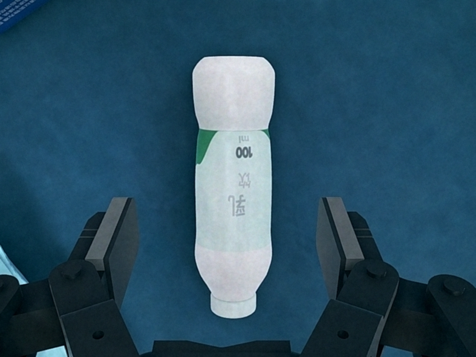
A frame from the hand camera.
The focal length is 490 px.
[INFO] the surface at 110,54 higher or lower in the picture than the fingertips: Higher.
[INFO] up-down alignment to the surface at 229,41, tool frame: Up: 1.6 inches.
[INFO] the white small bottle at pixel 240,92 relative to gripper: Right: 0.2 inches, up: 1.2 inches and forward: 2.0 inches.
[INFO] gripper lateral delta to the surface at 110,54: Left: 2.3 inches.
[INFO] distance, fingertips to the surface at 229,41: 4.0 inches.
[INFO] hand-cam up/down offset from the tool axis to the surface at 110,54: Up: 1.4 inches.
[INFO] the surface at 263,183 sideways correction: Right: 0.6 inches.
